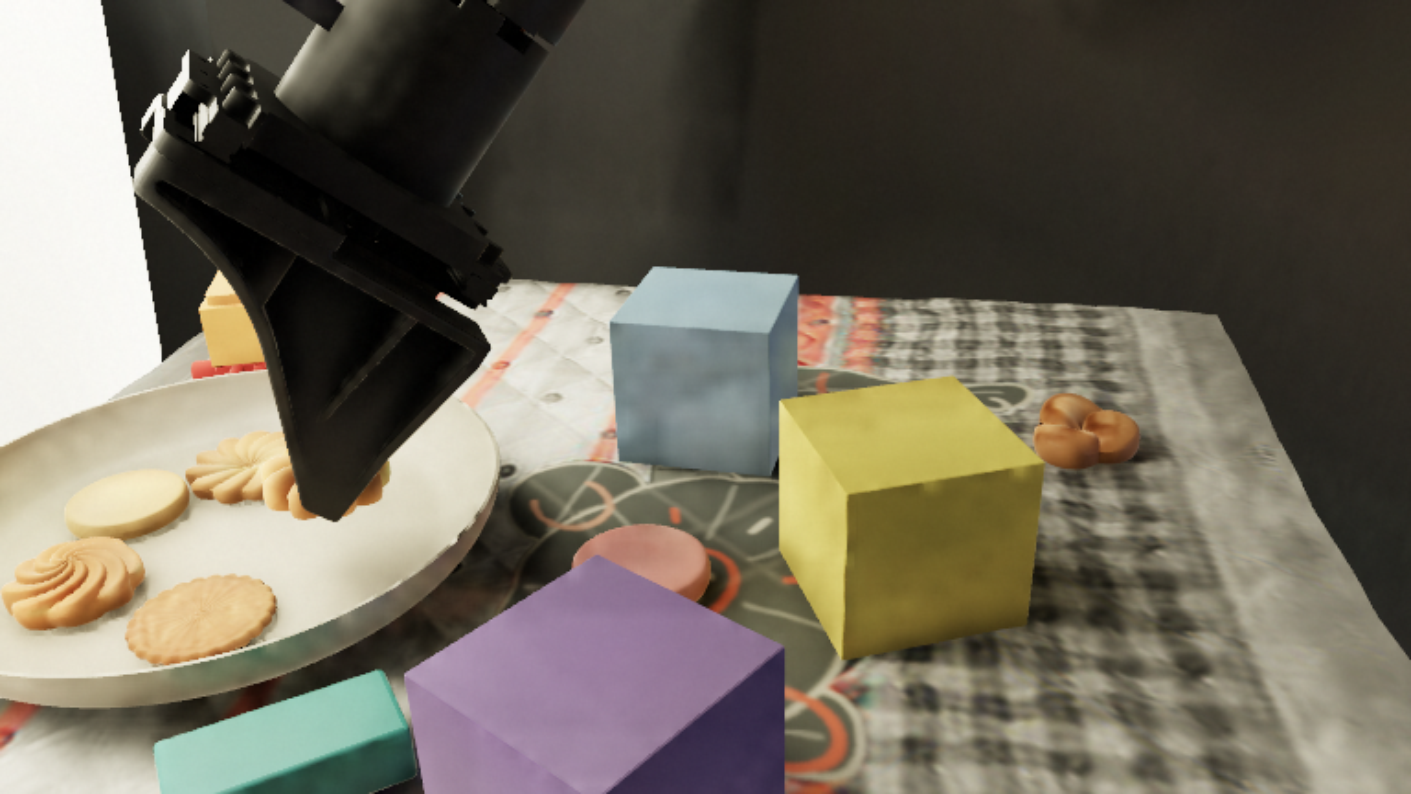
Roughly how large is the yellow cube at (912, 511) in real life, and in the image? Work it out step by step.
True span: about 8.2 cm
Edge pixels: (894, 384), (931, 643)
Span in pixels = sqrt((931 - 894)^2 + (643 - 384)^2) = 262 px
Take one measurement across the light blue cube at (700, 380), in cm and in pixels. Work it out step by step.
True span: about 8.1 cm
Edge pixels: (696, 468), (707, 270)
Span in pixels = sqrt((707 - 696)^2 + (468 - 270)^2) = 198 px
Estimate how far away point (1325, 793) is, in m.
0.30
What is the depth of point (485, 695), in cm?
25.0
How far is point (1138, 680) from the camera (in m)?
0.34
